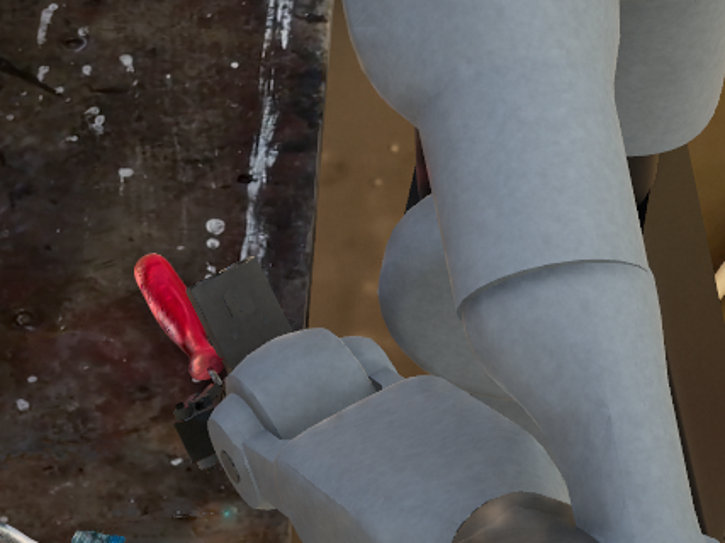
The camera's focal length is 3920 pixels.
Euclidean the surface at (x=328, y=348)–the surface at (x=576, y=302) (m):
0.3
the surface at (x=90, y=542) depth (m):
2.2
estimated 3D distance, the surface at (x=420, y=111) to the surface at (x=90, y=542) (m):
0.5
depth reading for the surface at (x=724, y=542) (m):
2.4
